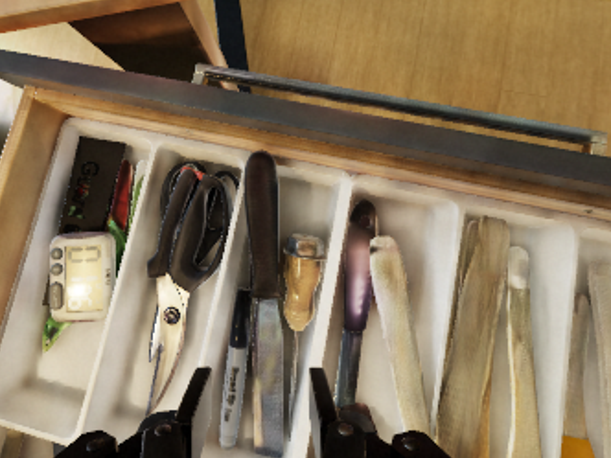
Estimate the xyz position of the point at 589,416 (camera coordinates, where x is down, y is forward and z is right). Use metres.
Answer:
(0.151, 0.367, 0.239)

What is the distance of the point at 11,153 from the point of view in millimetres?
258

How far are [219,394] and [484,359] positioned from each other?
9.60 inches

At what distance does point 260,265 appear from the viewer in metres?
0.310

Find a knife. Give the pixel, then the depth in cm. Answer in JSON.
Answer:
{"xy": [267, 357], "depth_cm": 33.9}

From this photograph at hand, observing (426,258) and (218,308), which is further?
(426,258)

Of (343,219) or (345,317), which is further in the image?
(345,317)

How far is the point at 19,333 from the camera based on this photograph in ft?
1.066

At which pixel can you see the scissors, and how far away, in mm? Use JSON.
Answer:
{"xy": [186, 274], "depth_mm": 327}

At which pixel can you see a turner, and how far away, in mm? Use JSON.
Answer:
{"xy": [354, 343], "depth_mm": 354}

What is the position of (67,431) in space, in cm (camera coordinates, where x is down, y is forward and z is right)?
(16.9, 31.8, -21.4)

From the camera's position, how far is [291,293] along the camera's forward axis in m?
0.328

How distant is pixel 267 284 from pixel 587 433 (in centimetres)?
30.5

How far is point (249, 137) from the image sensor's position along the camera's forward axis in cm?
26.4

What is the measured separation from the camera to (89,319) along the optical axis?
33.1 centimetres

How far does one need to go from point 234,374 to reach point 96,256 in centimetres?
17.2

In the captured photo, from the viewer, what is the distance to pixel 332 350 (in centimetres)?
35.8

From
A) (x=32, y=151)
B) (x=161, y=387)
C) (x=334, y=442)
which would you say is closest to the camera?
(x=334, y=442)

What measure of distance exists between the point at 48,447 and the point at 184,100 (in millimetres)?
365

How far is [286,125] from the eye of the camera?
0.239 metres
